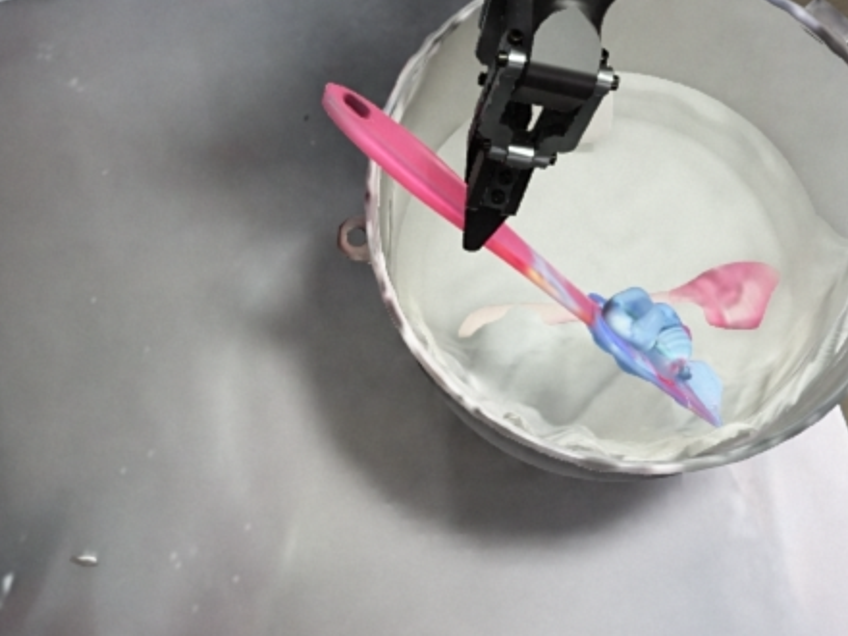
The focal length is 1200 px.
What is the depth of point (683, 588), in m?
0.680
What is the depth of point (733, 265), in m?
0.662
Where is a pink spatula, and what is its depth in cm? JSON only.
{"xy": [627, 332], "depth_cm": 53.5}
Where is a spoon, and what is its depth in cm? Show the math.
Location: (729, 309)
Endpoints: (714, 268), (714, 325)
Size in pixels = 325 - 268 = 57 px
Actual size ≈ 3.2 cm
Distance from the camera = focal length × actual size / size in pixels = 1200 × 3.2 / 57 = 67.4 cm
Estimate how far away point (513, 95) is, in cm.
41.2
